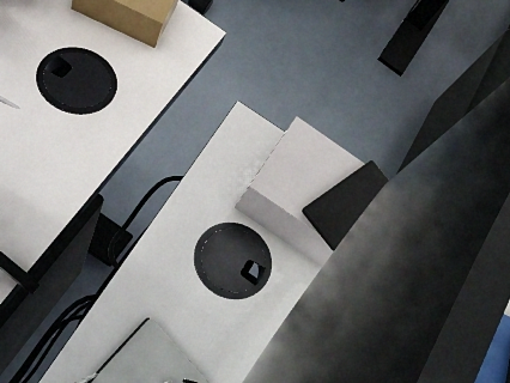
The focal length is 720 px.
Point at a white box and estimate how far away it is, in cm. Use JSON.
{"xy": [314, 154], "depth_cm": 83.6}
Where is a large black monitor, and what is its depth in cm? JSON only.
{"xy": [426, 257], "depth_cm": 35.4}
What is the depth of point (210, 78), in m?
1.856
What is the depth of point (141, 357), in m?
0.729
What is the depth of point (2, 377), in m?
1.397
